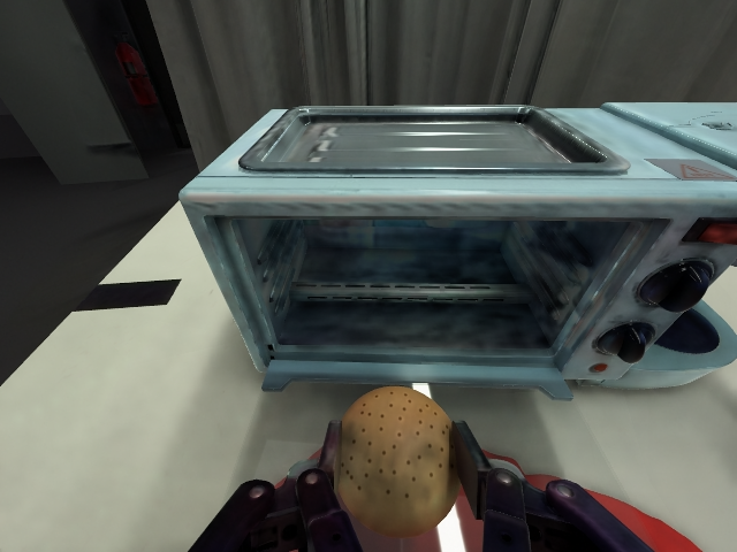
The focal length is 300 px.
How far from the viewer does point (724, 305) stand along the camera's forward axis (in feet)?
1.22

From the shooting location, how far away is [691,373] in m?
0.26

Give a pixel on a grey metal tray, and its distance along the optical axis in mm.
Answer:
(508, 144), 229 mm

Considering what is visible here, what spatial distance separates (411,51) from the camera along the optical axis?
61.25 inches

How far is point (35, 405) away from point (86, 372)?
4.2cm

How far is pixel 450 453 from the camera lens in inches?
5.81

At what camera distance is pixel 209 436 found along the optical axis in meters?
0.26

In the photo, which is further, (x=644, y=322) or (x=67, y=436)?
(x=67, y=436)

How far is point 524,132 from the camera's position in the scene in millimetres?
254

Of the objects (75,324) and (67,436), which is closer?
(67,436)

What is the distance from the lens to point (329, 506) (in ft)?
0.32

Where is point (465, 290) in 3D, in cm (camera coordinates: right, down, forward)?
(9.6, 1.4, 29.8)

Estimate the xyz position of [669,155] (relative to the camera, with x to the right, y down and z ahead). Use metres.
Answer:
(0.190, -0.076, 0.191)

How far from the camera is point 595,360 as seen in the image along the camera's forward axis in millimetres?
242

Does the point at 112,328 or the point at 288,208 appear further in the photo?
the point at 112,328

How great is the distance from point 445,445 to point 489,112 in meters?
0.28

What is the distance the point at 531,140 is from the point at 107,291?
0.52m

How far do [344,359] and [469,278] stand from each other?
16.7 cm

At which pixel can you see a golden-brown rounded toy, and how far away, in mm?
[392,435], 147 mm
